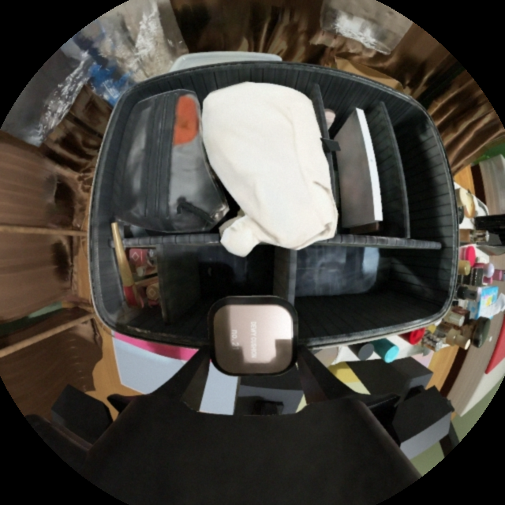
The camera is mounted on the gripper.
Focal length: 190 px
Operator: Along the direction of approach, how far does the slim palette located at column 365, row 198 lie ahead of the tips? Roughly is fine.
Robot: Around 6 inches to go.
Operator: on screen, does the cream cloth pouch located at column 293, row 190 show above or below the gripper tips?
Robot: In the 2D image, the cream cloth pouch located at column 293, row 190 is above the gripper tips.
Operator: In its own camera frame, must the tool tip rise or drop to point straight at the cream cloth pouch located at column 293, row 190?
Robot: It has to go up to point at the cream cloth pouch located at column 293, row 190.
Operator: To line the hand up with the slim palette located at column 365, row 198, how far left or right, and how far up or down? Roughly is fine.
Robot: Just 6 inches right and 4 inches up.
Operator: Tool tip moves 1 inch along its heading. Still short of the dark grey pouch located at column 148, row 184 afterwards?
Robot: yes
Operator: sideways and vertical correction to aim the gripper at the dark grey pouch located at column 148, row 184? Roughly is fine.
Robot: Go 4 inches left and 5 inches up.
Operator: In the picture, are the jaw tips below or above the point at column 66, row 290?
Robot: The jaw tips appear below the point at column 66, row 290 in the picture.
